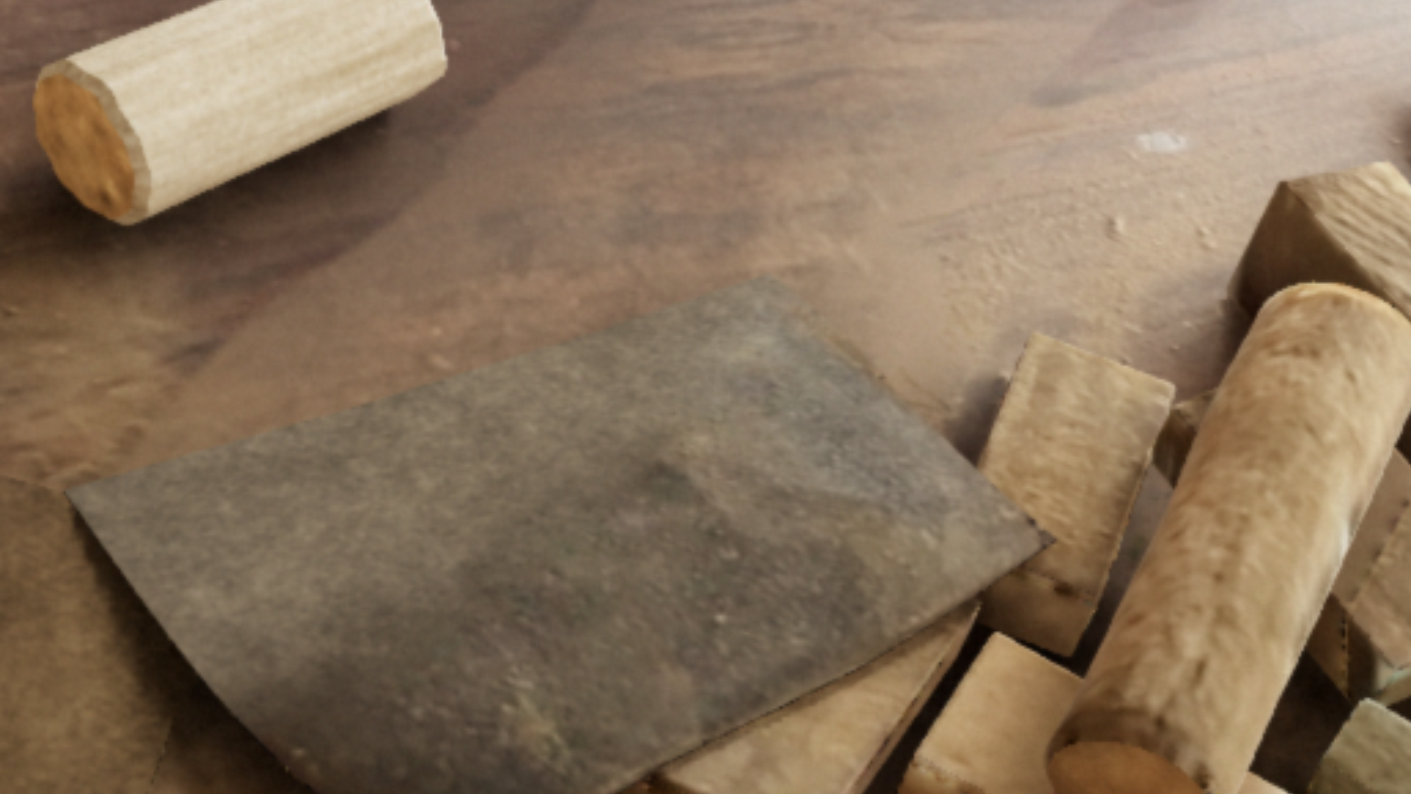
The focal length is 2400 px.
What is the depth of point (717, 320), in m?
0.314
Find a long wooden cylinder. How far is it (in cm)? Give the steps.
Position in the image: (1236, 616)
Edge pixels: (1158, 525), (1322, 604)
Size in the image = √((1322 − 1158)² + (604 − 525)²) = 182 px
Physical size ≈ 2.1 cm
Distance = focal length × physical size / size in the image = 2400 × 2.1 / 182 = 27.7 cm
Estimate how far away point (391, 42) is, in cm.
31.0
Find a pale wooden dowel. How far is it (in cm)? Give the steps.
Position in the image: (207, 130)
Edge pixels: (49, 160), (433, 7)
Size in the image = √((433 − 49)² + (160 − 7)²) = 413 px
Physical size ≈ 5.2 cm
Distance = focal length × physical size / size in the image = 2400 × 5.2 / 413 = 30.2 cm
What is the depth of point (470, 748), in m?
0.255
